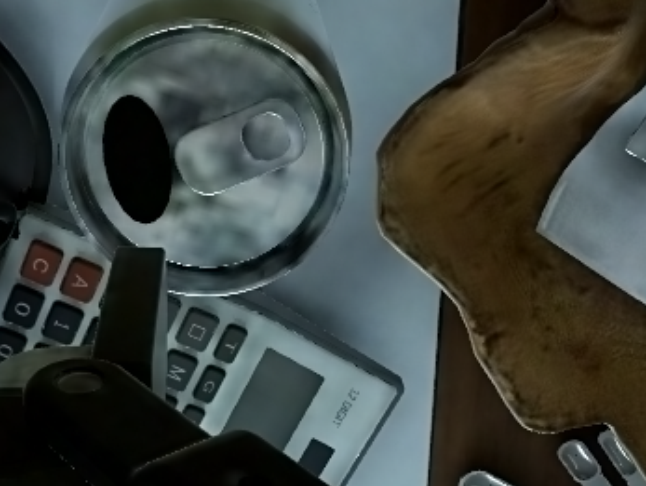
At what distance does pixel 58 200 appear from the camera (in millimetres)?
362

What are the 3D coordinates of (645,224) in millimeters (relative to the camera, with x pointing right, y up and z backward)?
(99, 5, -342)

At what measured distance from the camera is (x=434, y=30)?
1.144ft

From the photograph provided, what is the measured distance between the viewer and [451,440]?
1.350 ft

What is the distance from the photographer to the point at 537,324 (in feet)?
1.107

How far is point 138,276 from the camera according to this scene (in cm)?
14.5

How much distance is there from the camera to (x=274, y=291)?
15.00 inches

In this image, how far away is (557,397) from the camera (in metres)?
0.346

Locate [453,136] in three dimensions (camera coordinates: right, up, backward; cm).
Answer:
(3.7, 3.0, -31.2)

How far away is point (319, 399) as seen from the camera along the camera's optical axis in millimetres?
373

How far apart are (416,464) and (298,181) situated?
0.775 feet

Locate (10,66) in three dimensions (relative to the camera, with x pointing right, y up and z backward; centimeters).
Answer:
(-9.3, 5.2, -32.4)

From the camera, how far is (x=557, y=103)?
319 millimetres
